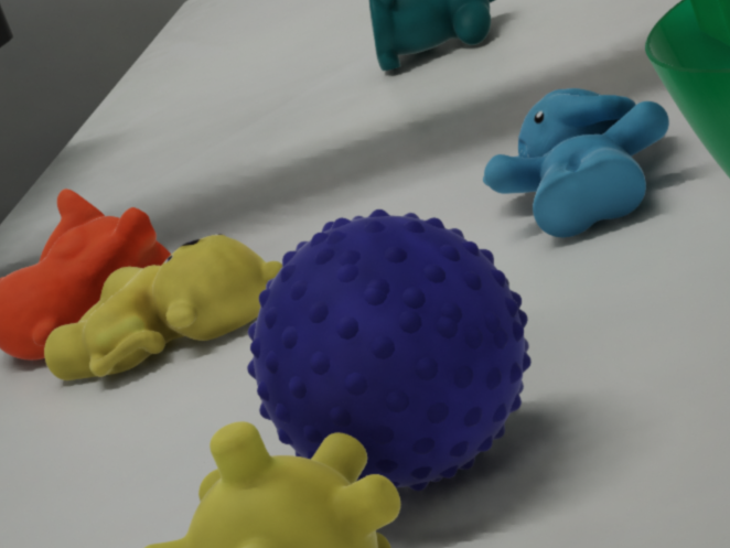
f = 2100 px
distance camera to the yellow toy at (116, 330) (centimeters):
83.4
nearest to cam (the light blue toy at (569, 125)|the purple ball at (328, 342)):
purple ball
the teal toy at (404, 9) depth (centimeters):
112.2
depth reading for the spot at (245, 116) (centimeters):
117.0
the spot at (121, 476) depth estimate (centimeters):
74.3
